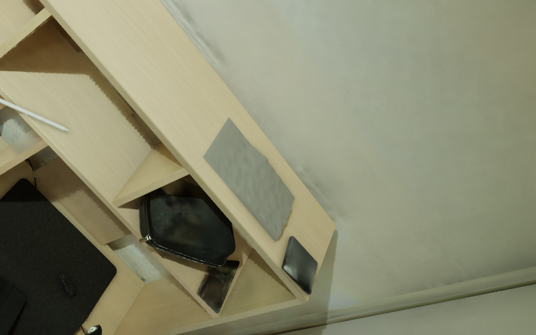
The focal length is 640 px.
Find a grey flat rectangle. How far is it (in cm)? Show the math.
Location: (244, 162)
Edges: (216, 136), (286, 218)
Size in the image = √((286 - 216)² + (218 - 136)²) = 108 px
Real size ≈ 24.6 cm
Distance = focal length × real size / size in the image = 640 × 24.6 / 108 = 145.8 cm
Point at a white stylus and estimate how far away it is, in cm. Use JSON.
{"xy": [19, 109], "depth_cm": 132.7}
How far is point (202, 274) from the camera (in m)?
1.580
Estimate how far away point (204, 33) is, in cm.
142.3
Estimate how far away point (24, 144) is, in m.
1.549
